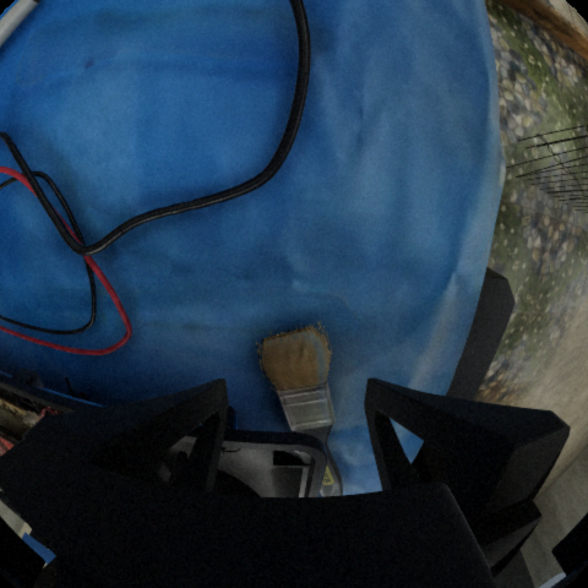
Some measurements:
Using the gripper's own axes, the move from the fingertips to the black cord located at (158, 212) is 5.6 cm to the left, 7.3 cm up and 1.0 cm forward.
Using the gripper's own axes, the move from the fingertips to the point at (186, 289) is 5.1 cm to the left, 3.7 cm up and 2.7 cm forward.
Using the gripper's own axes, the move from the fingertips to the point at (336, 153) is 1.6 cm to the right, 9.5 cm up and 1.6 cm forward.
